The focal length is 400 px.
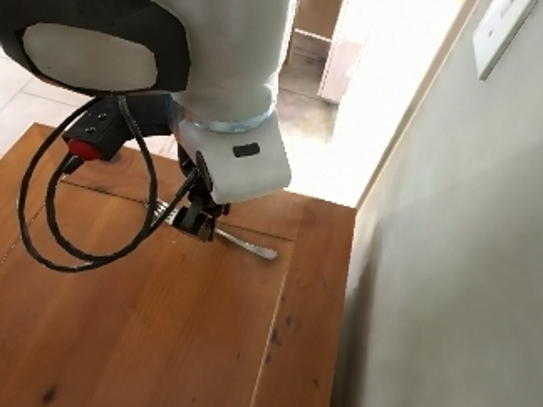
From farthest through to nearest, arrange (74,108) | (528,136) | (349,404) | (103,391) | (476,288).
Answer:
(74,108) → (349,404) → (103,391) → (476,288) → (528,136)

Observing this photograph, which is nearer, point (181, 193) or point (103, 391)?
point (181, 193)

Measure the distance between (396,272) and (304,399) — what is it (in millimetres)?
172

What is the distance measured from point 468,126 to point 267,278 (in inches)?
11.79

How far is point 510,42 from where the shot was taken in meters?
0.30

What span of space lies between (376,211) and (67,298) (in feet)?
1.40

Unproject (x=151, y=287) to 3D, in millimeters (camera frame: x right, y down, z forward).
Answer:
(-135, 96, 497)

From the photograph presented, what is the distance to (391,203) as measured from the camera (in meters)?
0.55

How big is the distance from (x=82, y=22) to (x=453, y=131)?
32.6 centimetres

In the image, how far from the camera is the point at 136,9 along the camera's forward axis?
22.9cm

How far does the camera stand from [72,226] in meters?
0.53

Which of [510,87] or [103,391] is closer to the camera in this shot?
[510,87]

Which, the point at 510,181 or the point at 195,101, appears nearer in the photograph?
the point at 510,181

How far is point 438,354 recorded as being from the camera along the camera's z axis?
30.2 cm

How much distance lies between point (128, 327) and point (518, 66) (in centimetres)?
45.8

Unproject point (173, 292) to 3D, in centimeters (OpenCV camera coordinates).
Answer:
(-11.1, 10.3, 49.6)

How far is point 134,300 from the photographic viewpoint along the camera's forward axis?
487 millimetres

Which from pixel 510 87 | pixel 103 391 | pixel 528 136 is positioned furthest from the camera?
pixel 103 391

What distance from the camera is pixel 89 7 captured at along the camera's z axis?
22.4cm

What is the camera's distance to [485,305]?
9.92 inches

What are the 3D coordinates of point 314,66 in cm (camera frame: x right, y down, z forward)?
(23.9, -74.4, 213.5)

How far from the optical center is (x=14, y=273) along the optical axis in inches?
19.31

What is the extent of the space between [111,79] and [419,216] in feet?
1.04
